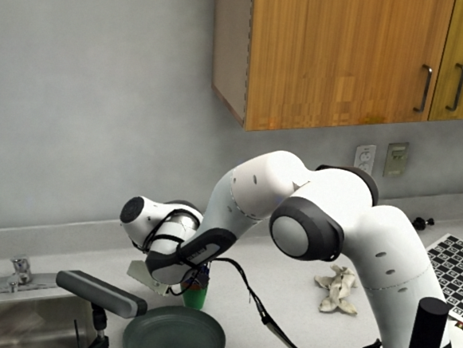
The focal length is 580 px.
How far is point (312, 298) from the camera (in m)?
1.610
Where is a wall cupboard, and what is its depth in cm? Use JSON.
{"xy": [228, 38], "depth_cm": 140.7}
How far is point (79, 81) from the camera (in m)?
1.548
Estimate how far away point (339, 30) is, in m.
1.255
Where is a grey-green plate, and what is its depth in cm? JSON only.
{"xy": [201, 343], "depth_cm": 143.0}
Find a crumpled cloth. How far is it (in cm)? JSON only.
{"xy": [343, 287], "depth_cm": 155.4}
